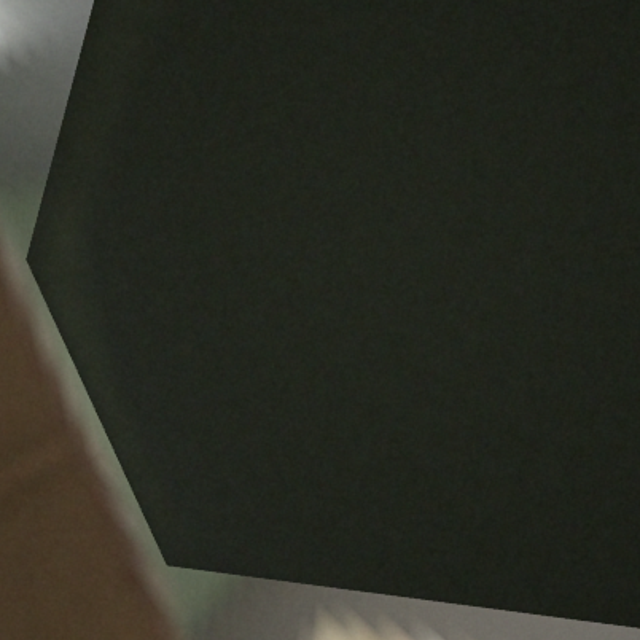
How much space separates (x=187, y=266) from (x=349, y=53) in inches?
45.35

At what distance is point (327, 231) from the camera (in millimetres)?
1129

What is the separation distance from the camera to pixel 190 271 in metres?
1.700

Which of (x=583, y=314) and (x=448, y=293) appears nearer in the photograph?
(x=583, y=314)

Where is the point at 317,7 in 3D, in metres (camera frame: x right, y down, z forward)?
(-0.007, -0.857, 0.897)

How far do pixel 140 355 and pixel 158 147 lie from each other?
1.271 metres

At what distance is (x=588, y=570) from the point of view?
3.149 ft

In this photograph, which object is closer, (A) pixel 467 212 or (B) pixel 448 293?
(A) pixel 467 212

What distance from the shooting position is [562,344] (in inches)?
31.82

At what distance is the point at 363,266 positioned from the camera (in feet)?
3.559

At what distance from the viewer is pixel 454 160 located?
814 millimetres

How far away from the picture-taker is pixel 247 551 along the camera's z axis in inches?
86.43

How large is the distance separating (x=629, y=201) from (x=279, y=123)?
0.952 meters

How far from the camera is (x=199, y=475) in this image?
7.537 ft

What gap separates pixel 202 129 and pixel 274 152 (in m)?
0.386

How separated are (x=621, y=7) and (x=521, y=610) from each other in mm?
1506

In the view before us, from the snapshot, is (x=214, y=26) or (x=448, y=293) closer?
(x=448, y=293)

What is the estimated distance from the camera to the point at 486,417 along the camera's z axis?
0.996 metres

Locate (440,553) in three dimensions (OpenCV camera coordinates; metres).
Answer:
(0.399, 0.737, 1.271)

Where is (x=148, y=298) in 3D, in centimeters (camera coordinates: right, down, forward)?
(-90.8, -15.1, 203.9)

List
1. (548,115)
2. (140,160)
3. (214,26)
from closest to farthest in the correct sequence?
(548,115), (214,26), (140,160)

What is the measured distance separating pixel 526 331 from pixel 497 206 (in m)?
0.307

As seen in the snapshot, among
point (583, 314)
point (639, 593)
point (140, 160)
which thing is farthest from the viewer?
point (140, 160)
